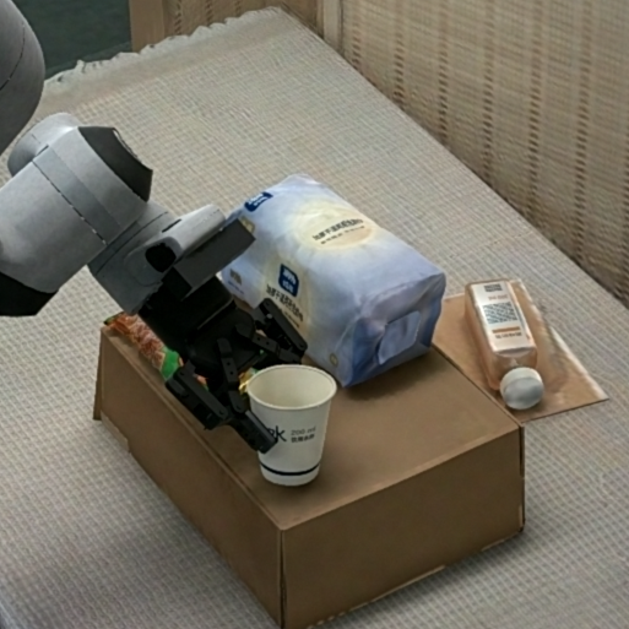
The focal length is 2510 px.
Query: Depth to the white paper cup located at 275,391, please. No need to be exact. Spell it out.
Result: two hundred twenty-one centimetres
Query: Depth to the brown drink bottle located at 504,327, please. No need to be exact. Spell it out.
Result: two hundred fifty-one centimetres
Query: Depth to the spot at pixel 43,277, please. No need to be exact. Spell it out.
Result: two hundred nine centimetres
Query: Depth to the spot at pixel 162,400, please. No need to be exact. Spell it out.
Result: two hundred thirty-three centimetres
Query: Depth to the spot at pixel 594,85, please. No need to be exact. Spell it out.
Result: two hundred eighty-one centimetres
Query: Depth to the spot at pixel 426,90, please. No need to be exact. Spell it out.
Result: two hundred ninety-nine centimetres
